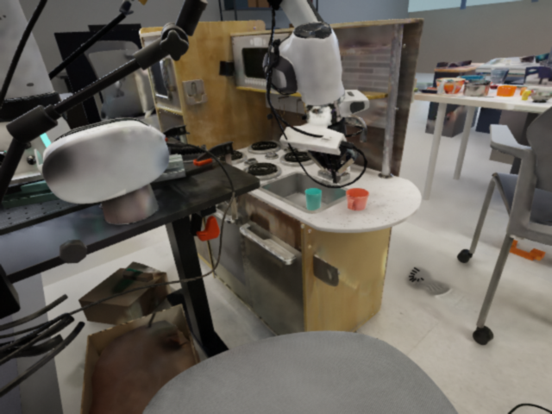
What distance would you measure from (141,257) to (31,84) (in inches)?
47.43

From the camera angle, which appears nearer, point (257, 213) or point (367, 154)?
point (257, 213)

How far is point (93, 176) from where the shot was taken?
0.481 meters

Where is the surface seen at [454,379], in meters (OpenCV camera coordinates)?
(0.548, 0.529, 0.991)

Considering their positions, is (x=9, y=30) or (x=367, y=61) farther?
(x=367, y=61)

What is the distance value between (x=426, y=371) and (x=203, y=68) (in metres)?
1.243

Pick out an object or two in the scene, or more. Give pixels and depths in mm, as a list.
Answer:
- orange-red mug [355, 199]: 795 mm
- headset [137, 146]: 501 mm
- gray chair [530, 203]: 908 mm
- open carton [175, 311]: 871 mm
- dark gray door [282, 296]: 1021 mm

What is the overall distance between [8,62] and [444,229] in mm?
1832

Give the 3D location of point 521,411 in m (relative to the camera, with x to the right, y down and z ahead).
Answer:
(0.683, 0.570, 0.897)

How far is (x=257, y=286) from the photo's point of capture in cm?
115.0

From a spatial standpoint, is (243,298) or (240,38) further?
(243,298)

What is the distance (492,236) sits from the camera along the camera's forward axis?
5.388ft

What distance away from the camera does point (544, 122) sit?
80.7 cm

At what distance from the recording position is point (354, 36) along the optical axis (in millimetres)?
917

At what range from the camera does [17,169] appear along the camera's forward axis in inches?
23.65

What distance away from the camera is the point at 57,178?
0.460 m

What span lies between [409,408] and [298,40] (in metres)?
0.613

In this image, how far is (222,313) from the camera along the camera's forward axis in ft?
4.208
